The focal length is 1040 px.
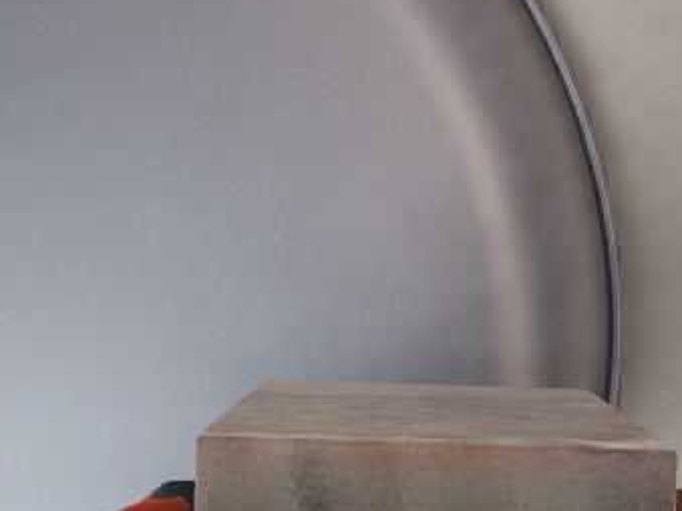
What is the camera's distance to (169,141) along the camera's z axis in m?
0.191

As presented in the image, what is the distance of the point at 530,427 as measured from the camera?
0.362ft

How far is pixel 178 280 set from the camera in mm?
191

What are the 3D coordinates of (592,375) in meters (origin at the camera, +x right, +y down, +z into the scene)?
(0.048, 0.023, 0.196)

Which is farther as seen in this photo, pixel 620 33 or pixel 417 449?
pixel 620 33

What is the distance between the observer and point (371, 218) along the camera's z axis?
0.188 metres

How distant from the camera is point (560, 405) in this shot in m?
0.129

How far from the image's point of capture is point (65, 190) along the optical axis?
0.192 m

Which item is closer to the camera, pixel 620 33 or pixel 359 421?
pixel 359 421

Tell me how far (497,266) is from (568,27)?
0.051 m

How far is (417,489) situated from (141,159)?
10.8 centimetres

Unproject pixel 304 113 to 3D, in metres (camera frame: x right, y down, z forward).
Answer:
(-0.006, -0.025, 0.189)

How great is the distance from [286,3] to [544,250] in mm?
64

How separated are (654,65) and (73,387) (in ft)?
0.414

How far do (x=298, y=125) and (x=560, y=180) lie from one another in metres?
0.049

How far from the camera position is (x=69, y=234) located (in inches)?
7.58

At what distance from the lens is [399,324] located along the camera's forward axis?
0.619 feet

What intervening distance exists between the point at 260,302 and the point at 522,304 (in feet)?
0.156

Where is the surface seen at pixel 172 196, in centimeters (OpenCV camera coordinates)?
(-3.1, -1.1, 19.1)

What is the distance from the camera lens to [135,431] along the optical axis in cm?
19.3
